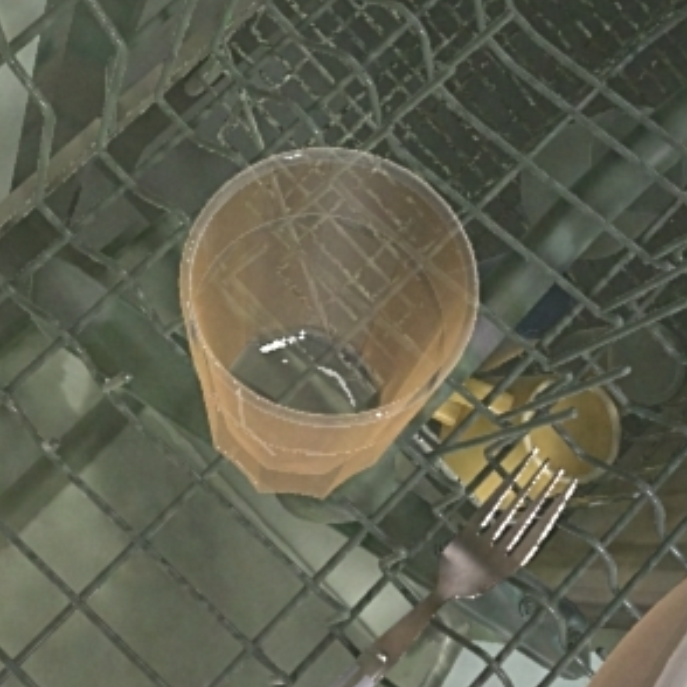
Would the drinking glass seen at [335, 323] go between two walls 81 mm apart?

Nope

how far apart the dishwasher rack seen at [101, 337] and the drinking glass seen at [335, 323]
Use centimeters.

10.0 cm

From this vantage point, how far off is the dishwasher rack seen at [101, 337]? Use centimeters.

Roughly 48.1 cm.

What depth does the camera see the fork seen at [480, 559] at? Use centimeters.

The depth is 47.7 cm.

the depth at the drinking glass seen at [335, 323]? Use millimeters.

Approximately 440 mm.

